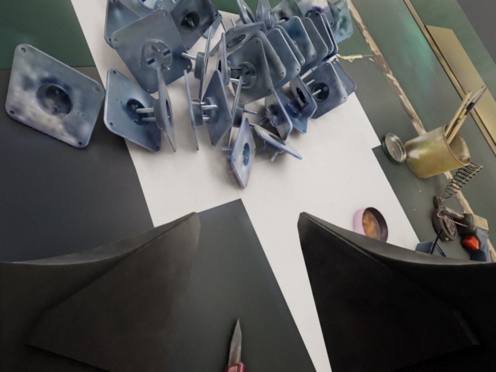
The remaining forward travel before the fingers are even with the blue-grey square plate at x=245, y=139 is 0.147 metres.
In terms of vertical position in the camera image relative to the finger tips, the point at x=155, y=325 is further down.
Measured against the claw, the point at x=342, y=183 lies right.
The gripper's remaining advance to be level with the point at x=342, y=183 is 0.193 metres.
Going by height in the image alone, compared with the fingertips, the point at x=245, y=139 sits higher.
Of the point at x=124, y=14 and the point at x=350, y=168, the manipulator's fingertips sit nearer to the point at x=124, y=14.
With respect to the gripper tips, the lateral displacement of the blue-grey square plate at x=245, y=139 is 0.004 metres to the left.
